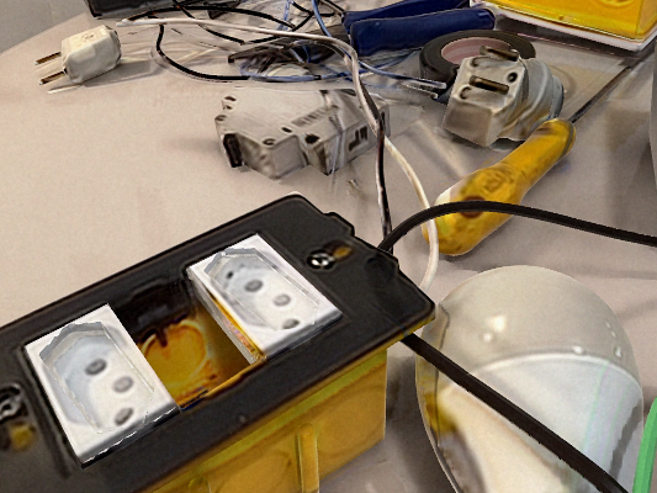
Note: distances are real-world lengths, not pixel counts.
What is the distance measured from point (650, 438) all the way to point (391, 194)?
190 mm

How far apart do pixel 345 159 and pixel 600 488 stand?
223 millimetres

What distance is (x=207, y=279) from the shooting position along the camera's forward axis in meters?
0.189

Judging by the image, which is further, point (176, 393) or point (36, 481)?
point (176, 393)

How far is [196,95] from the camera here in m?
0.416

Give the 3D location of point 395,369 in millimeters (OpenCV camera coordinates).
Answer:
(23, 42, 234)

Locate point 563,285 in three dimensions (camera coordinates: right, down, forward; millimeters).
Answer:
(60, 10, 175)

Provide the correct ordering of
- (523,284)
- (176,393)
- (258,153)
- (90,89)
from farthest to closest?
(90,89) > (258,153) > (176,393) > (523,284)

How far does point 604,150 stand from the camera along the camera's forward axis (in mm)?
327

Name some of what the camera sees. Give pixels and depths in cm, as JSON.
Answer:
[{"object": "yellow screwdriver", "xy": [503, 175], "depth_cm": 27.8}, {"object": "electrical plug", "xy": [524, 91], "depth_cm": 31.5}, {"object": "black wire", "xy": [417, 220], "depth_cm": 21.8}, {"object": "grey circuit breaker", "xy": [265, 143], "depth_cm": 32.5}, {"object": "green wire", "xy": [655, 425], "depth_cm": 14.3}]

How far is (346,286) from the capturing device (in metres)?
0.186

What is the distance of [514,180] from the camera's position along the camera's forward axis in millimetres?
280

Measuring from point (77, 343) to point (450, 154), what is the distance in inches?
8.41

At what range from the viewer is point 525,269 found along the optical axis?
0.183m

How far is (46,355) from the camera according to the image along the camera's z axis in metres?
0.175

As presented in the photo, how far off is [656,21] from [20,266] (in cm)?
37.2

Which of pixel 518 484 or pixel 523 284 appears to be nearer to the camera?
pixel 518 484

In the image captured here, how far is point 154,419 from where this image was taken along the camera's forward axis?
153 millimetres
